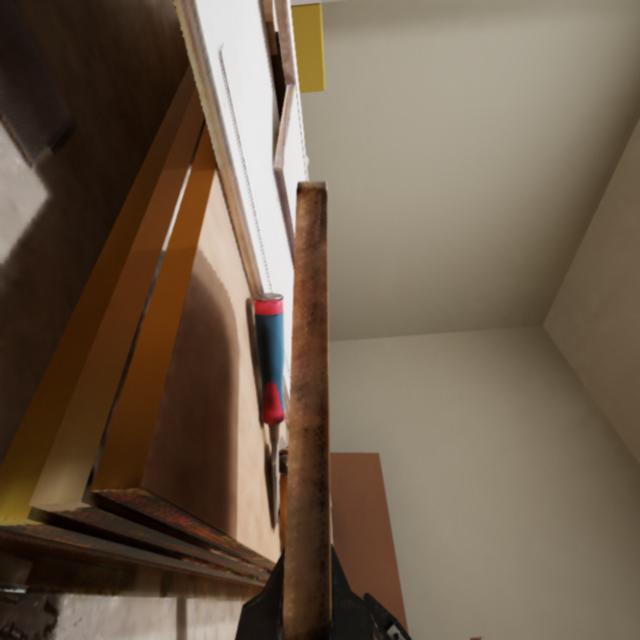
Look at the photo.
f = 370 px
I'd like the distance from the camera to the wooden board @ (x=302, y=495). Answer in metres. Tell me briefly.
Close to 0.117m.
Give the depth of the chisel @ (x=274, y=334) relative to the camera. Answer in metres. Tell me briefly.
Roughly 0.361m from the viewpoint.
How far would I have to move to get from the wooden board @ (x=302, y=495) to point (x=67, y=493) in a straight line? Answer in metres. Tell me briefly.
Estimated: 0.096m.
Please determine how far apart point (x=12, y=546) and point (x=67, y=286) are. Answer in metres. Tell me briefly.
Approximately 0.186m.
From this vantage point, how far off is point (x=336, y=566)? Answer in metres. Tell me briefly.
Estimated at 0.128m.
